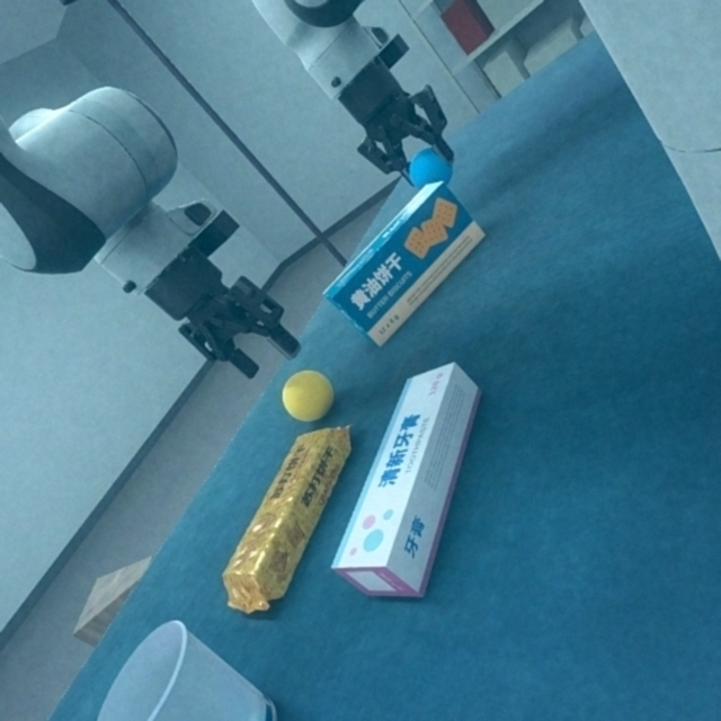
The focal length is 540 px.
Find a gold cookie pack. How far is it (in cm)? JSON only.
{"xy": [303, 482], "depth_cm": 50.7}
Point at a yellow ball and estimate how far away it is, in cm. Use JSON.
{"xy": [314, 391], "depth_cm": 63.3}
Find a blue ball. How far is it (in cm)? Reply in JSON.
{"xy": [426, 166], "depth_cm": 74.7}
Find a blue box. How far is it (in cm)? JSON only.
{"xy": [412, 272], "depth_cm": 67.9}
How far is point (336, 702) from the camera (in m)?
0.342
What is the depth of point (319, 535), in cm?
48.8
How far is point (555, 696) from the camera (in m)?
0.253
